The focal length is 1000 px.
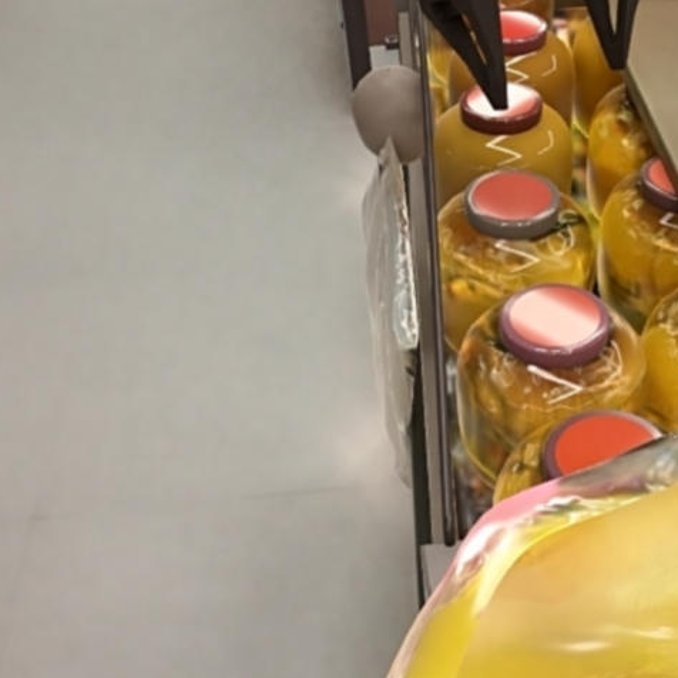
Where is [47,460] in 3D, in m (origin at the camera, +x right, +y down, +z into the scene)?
(-0.481, 0.209, 1.750)

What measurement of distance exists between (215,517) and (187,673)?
0.275 meters

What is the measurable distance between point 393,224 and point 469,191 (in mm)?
62

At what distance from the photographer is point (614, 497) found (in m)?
0.303

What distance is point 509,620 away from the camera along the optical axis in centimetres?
35.3

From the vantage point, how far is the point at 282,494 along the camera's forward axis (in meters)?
1.629

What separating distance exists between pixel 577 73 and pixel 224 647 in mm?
920

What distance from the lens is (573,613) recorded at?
13.27 inches

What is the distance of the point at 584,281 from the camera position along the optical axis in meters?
0.750

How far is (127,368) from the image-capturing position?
1.902 metres

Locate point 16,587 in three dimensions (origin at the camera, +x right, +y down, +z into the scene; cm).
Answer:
(-47.9, 37.7, 156.0)

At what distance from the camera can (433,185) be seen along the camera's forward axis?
2.157 ft

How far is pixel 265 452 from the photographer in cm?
170.3

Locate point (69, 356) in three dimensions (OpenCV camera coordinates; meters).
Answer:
(-0.490, 0.039, 1.944)

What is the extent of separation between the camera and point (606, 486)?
0.305 meters
